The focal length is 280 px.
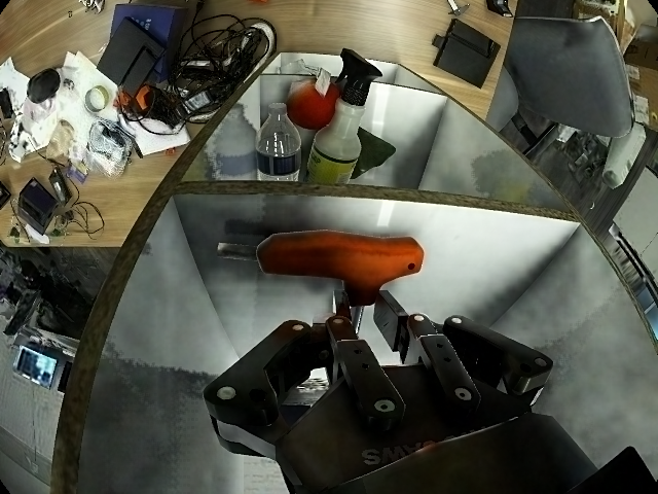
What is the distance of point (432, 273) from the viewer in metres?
0.188

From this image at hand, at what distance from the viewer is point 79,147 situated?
627mm

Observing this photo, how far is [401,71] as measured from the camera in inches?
21.73

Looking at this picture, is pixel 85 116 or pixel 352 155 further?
pixel 85 116

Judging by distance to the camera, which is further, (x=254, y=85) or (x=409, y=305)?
(x=254, y=85)

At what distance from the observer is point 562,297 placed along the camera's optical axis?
6.88 inches

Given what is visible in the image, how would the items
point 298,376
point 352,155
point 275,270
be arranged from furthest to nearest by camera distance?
point 352,155 > point 275,270 > point 298,376

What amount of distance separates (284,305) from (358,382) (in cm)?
13.7

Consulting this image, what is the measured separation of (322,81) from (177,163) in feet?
0.722

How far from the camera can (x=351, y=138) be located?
349 millimetres

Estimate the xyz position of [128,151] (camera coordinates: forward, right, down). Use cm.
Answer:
(67.5, -63.0, -29.8)

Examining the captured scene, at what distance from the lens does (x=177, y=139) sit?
2.237 feet

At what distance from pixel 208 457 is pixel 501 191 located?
37.2cm

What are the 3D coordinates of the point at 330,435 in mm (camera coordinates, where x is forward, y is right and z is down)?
(62, 0, 50)

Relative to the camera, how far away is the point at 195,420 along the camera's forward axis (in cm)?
14.2

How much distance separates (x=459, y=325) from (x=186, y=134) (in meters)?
0.813

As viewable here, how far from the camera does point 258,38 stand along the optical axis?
0.518m
